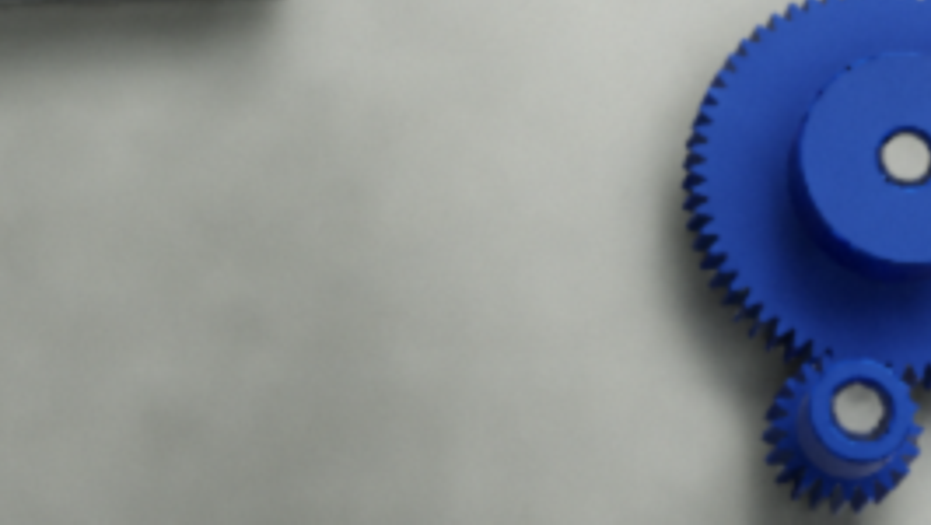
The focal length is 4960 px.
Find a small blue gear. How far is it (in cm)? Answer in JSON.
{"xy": [803, 456], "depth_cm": 73.6}
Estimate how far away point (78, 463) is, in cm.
73.6
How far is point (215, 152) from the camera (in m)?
0.754
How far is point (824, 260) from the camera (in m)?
0.747
